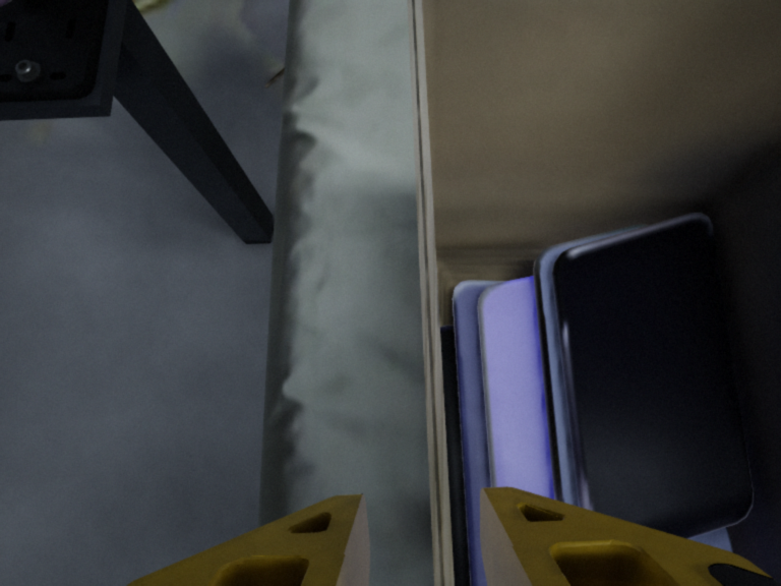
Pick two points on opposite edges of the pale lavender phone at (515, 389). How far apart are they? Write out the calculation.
True span ≈ 2.8 cm
Edge pixels: (484, 393), (543, 387)
Span in pixels = √((543 − 484)² + (393 − 387)²) = 59 px
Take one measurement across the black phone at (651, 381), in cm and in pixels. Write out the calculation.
True span ≈ 7.4 cm
Edge pixels: (565, 395), (733, 369)
Span in pixels = √((733 − 565)² + (395 − 369)²) = 170 px
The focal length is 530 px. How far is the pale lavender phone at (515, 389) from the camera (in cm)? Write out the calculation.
Depth = focal length × true span / span in pixels = 530 × 2.8 / 59 = 25.2 cm
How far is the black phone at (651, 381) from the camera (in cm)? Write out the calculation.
Depth = focal length × true span / span in pixels = 530 × 7.4 / 170 = 23.1 cm
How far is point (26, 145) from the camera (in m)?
0.87
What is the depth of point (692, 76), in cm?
17.1
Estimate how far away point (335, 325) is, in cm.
29.8
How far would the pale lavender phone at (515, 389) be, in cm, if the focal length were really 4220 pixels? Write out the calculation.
Depth = focal length × true span / span in pixels = 4220 × 2.8 / 59 = 200.3 cm
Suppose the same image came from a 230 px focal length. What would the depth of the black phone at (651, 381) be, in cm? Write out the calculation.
Depth = focal length × true span / span in pixels = 230 × 7.4 / 170 = 10.0 cm
